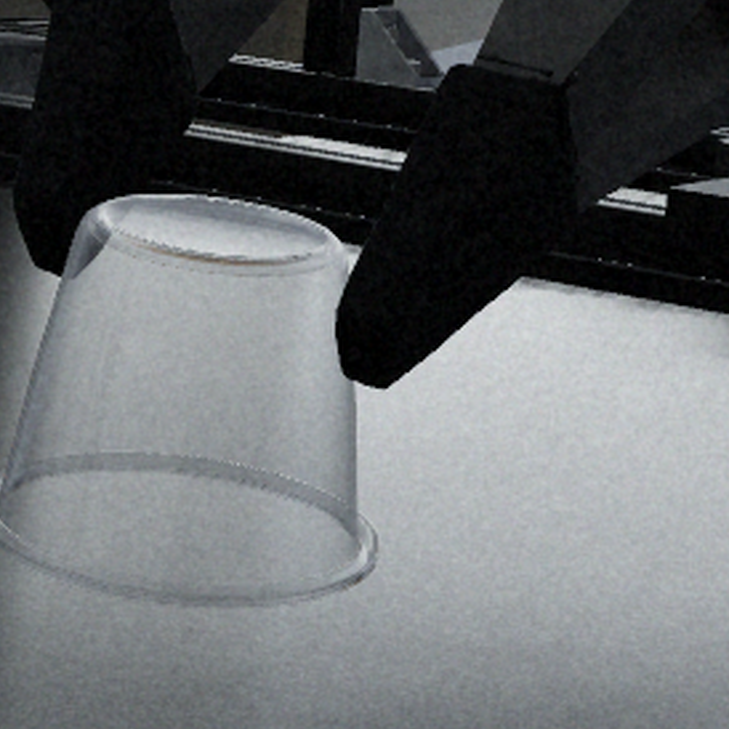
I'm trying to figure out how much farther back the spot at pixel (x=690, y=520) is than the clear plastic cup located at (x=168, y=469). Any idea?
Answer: That's about 172 mm.
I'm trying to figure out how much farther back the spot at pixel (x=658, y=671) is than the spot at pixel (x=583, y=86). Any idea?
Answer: That's about 83 mm.
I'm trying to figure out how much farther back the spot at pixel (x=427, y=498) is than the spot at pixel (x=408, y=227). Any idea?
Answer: That's about 171 mm.
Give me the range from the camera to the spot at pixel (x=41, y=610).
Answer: Its depth is about 388 mm.
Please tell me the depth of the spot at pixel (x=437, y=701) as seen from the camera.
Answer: 363 mm.
